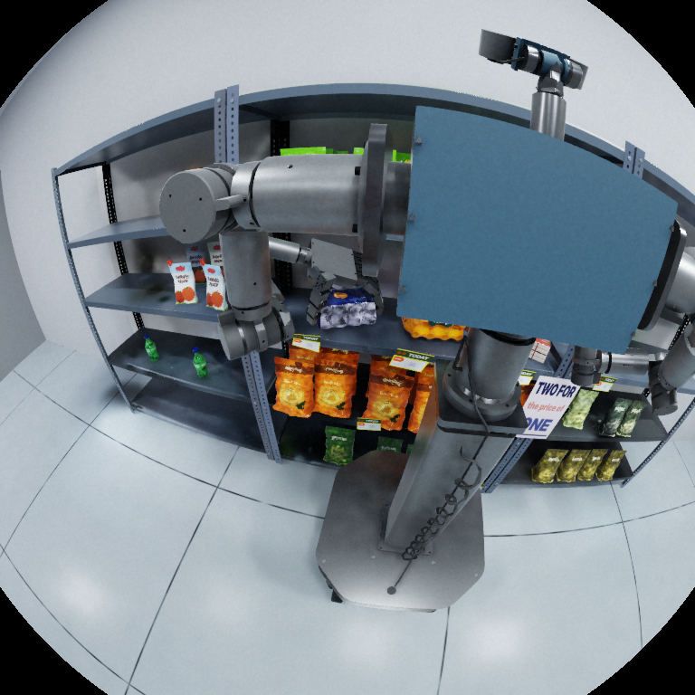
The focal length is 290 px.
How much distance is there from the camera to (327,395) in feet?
3.764

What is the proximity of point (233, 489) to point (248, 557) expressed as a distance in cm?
38.9

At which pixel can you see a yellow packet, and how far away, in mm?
(551, 459), 1166 mm

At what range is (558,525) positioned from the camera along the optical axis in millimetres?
1083

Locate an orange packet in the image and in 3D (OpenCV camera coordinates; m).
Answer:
(290, 386), at (-0.229, 0.157, 1.136)

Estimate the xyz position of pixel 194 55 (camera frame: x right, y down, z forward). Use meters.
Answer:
(-0.694, -1.321, 0.697)

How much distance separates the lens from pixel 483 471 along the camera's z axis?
1.503 ft

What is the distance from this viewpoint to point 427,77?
0.703 meters

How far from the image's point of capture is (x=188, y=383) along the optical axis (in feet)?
4.153

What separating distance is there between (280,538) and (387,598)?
665mm

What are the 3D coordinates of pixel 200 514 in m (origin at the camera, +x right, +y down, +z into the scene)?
(-0.736, 0.836, 1.160)

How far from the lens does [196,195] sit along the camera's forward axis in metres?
0.269

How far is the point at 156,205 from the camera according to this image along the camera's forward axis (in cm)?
116.9

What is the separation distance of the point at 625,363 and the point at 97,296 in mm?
2165

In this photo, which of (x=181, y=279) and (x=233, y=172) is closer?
(x=233, y=172)

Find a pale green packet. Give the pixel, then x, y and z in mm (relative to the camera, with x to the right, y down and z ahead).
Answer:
(574, 419), at (1035, 328, 1018)

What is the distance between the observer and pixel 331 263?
27.46 inches

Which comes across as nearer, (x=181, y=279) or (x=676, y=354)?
(x=676, y=354)

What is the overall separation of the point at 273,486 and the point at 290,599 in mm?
598
